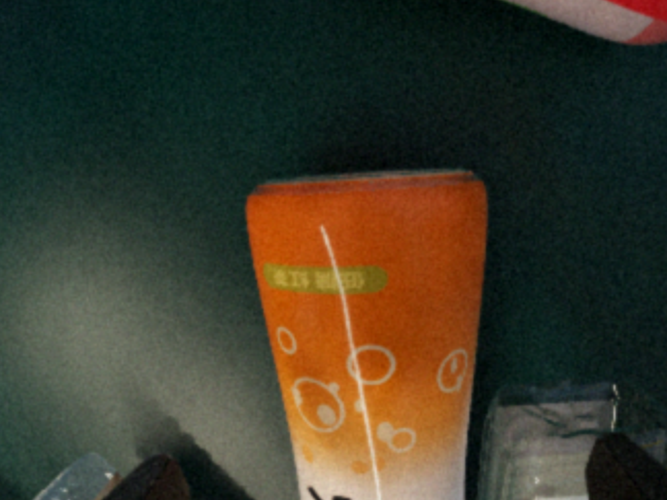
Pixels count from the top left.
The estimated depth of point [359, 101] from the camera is 167 millimeters.
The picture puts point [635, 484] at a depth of 71 millimeters.
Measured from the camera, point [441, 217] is 113 millimeters away.
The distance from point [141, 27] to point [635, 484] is 186 millimeters.
